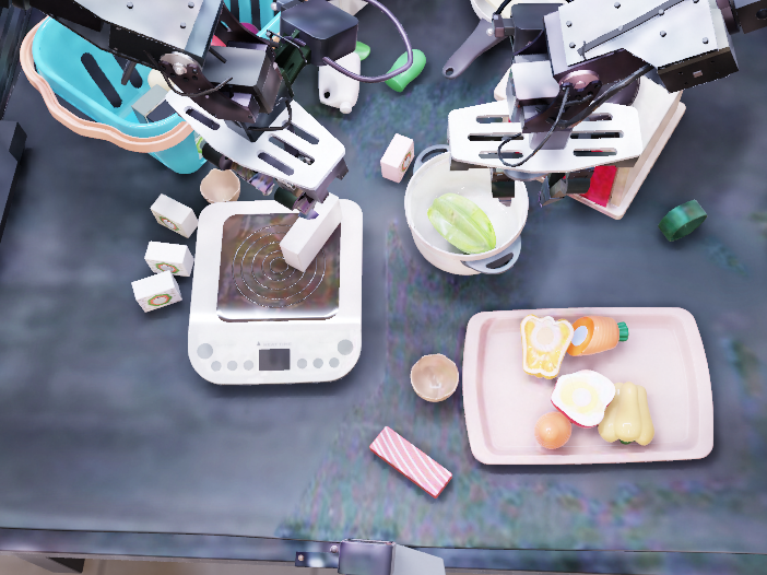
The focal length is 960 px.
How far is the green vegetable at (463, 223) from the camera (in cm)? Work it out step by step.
True span ≈ 4.6 cm
Opposite edges: (447, 240), (480, 207)
Apparent span = √((480 − 447)² + (240 − 207)²) = 47 px
Distance from the camera = focal length × true span ÷ apparent span = 960 × 4.6 ÷ 47 = 94.0 cm
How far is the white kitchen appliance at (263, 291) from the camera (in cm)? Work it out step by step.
True span ≈ 15.6 cm
Opposite edges: (192, 291), (361, 291)
Apparent span = 361 − 192 = 169 px
Distance from the camera = focal length × true span ÷ apparent span = 960 × 15.6 ÷ 169 = 88.6 cm
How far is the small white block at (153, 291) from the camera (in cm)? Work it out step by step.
True span ≈ 4.0 cm
Opposite edges: (135, 298), (177, 284)
Apparent span = √((177 − 135)² + (298 − 284)²) = 44 px
Distance from the camera = focal length × true span ÷ apparent span = 960 × 4.0 ÷ 44 = 87.3 cm
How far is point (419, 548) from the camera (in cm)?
82.8
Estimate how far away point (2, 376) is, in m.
0.89
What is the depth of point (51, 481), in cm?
84.7
